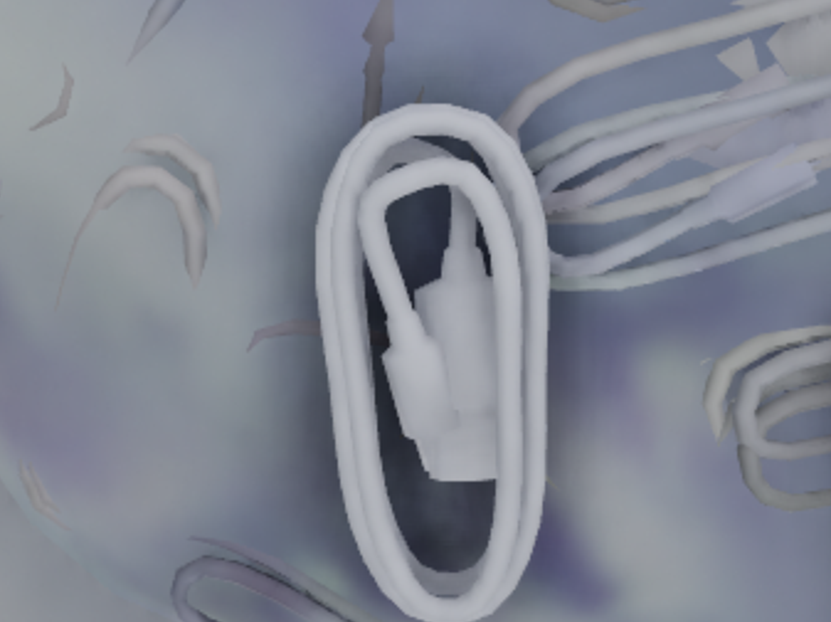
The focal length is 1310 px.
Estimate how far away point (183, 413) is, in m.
0.189
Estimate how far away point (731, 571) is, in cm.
19.3
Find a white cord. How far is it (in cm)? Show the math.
Location: (469, 420)
Edge pixels: (326, 364), (547, 364)
Size in pixels = 547 - 326 = 221 px
Actual size ≈ 2.9 cm
Distance from the camera = focal length × actual size / size in pixels = 1310 × 2.9 / 221 = 17.2 cm
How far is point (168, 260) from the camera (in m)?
0.179
